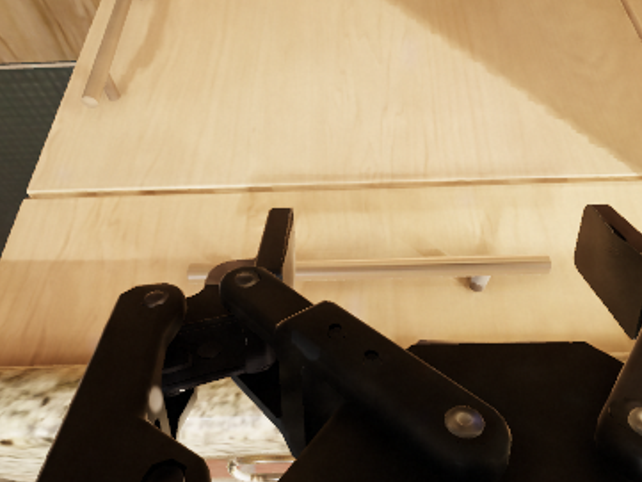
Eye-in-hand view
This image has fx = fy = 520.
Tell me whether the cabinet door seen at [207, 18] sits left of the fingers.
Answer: Yes
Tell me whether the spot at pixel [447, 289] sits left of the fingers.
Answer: No
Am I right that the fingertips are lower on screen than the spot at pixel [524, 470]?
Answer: No.
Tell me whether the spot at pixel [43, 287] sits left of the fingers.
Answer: Yes
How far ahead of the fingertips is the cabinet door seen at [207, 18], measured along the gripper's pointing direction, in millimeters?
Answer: Measured along the approach axis, the fingertips are short of the cabinet door seen at [207, 18] by 330 millimeters.
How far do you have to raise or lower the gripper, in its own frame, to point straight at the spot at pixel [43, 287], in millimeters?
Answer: The up/down offset of the spot at pixel [43, 287] from the tool axis, in the gripper's own frame, is 104 millimeters down.
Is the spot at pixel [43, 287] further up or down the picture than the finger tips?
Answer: The spot at pixel [43, 287] is further down in the picture.
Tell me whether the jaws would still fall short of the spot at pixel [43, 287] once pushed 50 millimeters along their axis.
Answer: Yes
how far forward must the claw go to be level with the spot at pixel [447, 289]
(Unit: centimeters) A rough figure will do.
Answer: To be level with the spot at pixel [447, 289], the gripper must still advance 11 centimeters.
